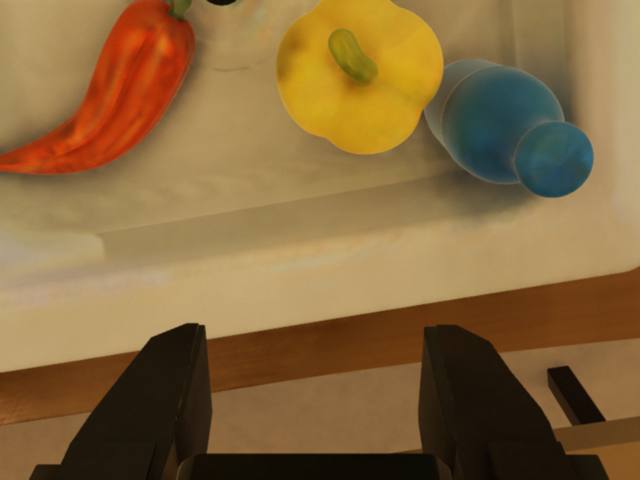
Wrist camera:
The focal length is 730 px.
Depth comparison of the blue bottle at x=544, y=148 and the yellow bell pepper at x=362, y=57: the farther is the yellow bell pepper.
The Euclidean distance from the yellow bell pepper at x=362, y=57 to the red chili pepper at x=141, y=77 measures 8.3 centimetres.
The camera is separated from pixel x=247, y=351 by 33.9 centimetres.
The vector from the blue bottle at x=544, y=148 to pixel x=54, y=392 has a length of 26.9 centimetres.
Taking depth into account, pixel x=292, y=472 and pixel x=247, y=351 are 27.0 centimetres apart.
